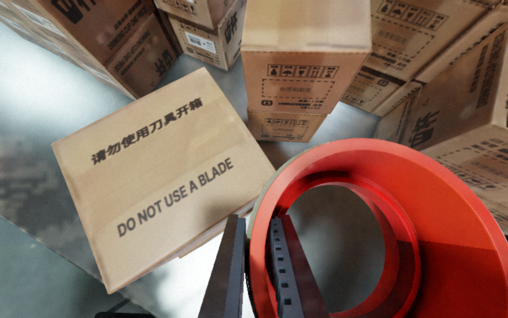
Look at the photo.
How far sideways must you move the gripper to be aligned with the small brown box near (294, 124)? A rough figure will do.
right by 7 centimeters
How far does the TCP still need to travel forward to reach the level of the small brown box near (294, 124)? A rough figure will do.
roughly 27 centimeters
